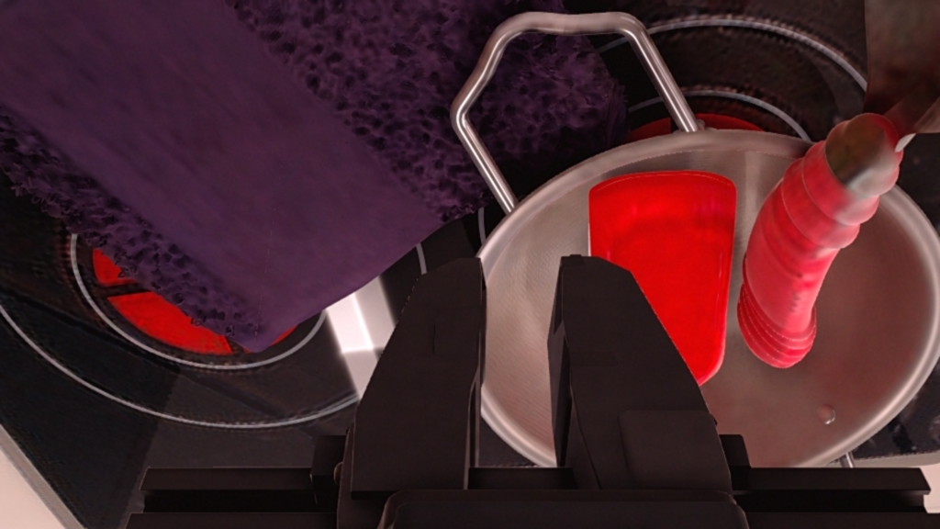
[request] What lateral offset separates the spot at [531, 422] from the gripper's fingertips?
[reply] Right 0.7 cm
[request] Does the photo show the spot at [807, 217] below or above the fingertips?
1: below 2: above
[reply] 2: above
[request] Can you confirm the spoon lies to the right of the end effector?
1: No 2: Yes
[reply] 2: Yes
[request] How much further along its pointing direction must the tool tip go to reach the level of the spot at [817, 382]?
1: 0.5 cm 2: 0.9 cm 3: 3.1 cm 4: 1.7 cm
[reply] 3: 3.1 cm
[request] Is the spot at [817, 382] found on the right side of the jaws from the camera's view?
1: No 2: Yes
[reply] 2: Yes
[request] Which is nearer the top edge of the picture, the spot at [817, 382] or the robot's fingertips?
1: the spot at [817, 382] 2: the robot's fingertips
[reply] 2: the robot's fingertips
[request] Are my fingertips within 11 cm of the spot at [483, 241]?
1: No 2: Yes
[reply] 2: Yes
